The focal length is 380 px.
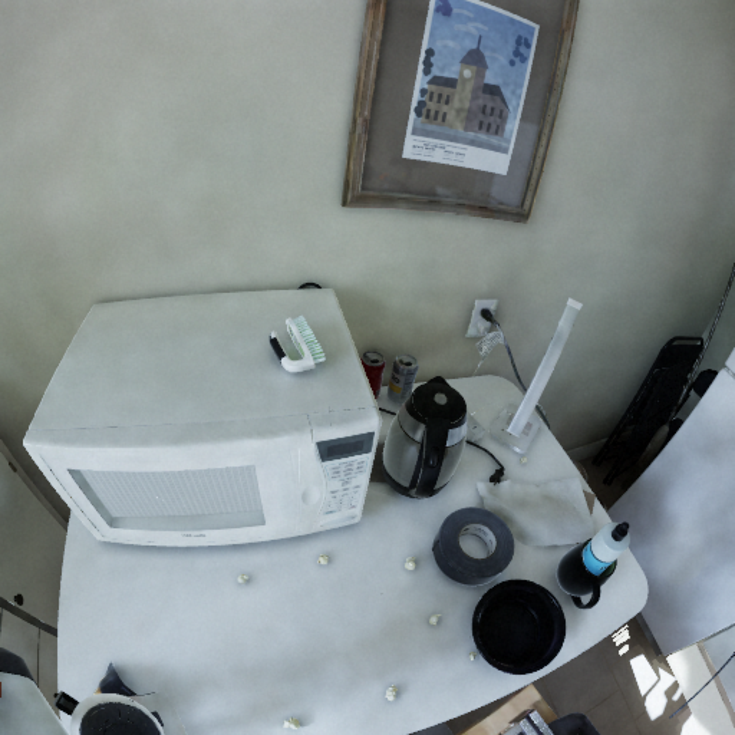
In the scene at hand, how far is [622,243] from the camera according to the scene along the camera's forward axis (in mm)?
960

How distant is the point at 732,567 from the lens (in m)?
0.736

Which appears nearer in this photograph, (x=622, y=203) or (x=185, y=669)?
(x=185, y=669)

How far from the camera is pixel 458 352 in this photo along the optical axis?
1053mm

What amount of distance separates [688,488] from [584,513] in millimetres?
686

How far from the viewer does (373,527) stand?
0.705 meters

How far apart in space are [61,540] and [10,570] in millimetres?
349

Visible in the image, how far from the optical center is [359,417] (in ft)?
1.675

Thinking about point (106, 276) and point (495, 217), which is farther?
point (495, 217)

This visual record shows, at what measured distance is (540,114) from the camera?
2.133ft

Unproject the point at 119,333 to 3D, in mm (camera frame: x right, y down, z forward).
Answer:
(-445, -61, 585)

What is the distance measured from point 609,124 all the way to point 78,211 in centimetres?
121.2

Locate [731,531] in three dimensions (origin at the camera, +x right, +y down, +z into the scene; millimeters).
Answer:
(1216, 549, 773)

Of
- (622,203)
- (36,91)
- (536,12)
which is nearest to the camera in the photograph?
(36,91)

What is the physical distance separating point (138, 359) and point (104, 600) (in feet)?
1.471

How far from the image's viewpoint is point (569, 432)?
5.332ft

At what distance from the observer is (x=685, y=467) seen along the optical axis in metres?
0.995

